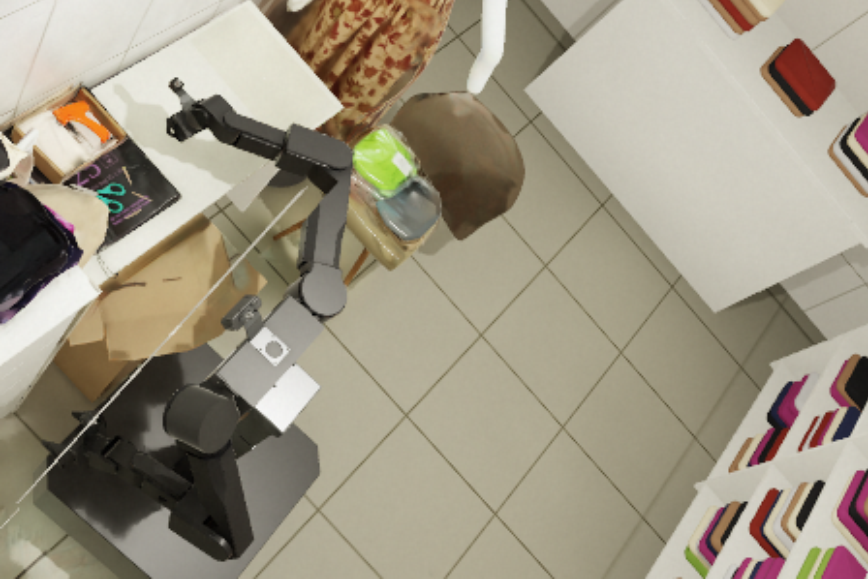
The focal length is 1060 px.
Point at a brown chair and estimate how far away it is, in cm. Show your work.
Location: (477, 173)
Edge pixels: (430, 93), (499, 216)
Size in the image = √((499 - 430)² + (216 - 93)²) = 141 px
Actual size ≈ 48.0 cm
Distance from the camera = focal length · actual size / size in the image = 1060 · 48.0 / 141 = 360.9 cm
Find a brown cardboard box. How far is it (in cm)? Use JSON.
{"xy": [47, 169], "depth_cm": 248.2}
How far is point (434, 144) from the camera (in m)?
3.424
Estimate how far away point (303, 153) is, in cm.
253.1
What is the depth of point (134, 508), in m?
2.860
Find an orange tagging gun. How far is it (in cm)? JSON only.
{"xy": [64, 115], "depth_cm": 252.7}
